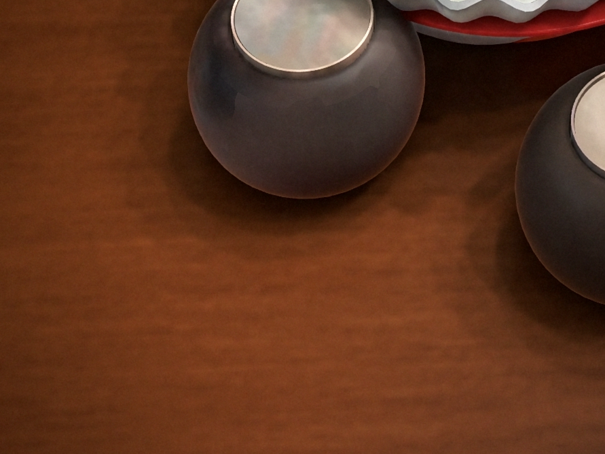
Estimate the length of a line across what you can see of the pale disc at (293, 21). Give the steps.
Actual size ≈ 4.1 cm
Edges: (230, 21), (373, 21)
Apparent size = 373 - 230 = 143 px
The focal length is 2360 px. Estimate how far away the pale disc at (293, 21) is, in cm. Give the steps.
Distance from the camera = focal length * actual size / apparent size = 2360 * 4.1 / 143 = 67.7 cm
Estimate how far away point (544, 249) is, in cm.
65.9
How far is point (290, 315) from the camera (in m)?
0.68
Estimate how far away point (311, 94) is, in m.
0.66
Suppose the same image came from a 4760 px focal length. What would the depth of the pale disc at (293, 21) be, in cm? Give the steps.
Distance from the camera = focal length * actual size / apparent size = 4760 * 4.1 / 143 = 136.5 cm
